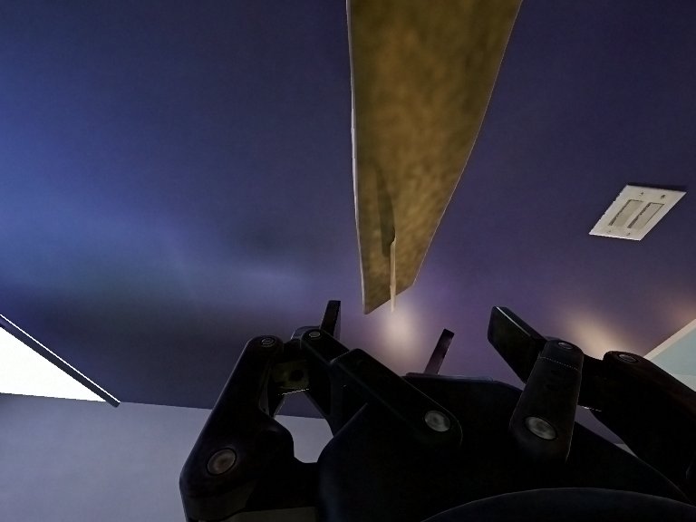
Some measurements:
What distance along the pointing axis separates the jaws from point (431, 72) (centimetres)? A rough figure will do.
1
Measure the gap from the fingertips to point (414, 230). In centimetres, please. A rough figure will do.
7
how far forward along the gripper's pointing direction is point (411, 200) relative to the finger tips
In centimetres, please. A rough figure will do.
4
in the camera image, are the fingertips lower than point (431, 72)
yes
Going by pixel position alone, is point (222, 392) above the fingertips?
no
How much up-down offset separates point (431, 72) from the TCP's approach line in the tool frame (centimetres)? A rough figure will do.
up: 13
